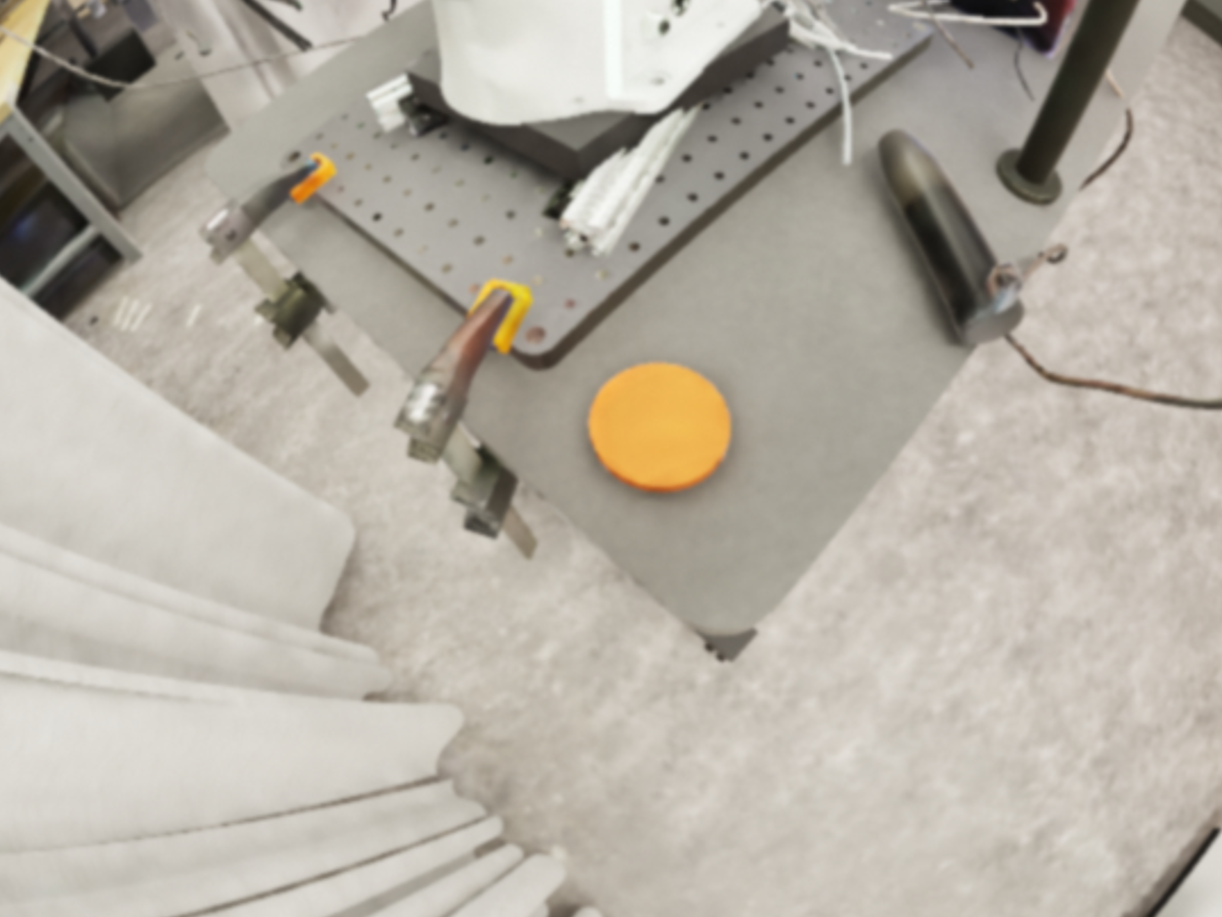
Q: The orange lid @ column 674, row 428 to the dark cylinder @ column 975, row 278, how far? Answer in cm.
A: Around 17.9 cm, point to point.
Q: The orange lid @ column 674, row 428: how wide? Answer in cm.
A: That'd be about 6.8 cm.
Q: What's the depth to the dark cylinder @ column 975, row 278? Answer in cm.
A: The dark cylinder @ column 975, row 278 sits about 30.4 cm away.
